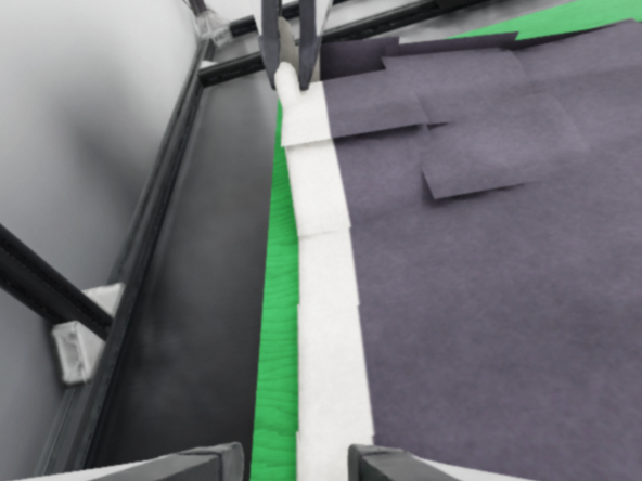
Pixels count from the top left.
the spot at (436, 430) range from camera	14.0 cm
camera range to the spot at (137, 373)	28.3 cm
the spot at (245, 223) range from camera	36.4 cm
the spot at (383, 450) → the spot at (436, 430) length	4.6 cm
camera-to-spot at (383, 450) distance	10.2 cm
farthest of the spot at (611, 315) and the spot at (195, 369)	the spot at (195, 369)
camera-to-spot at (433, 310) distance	17.1 cm
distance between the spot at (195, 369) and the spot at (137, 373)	4.6 cm
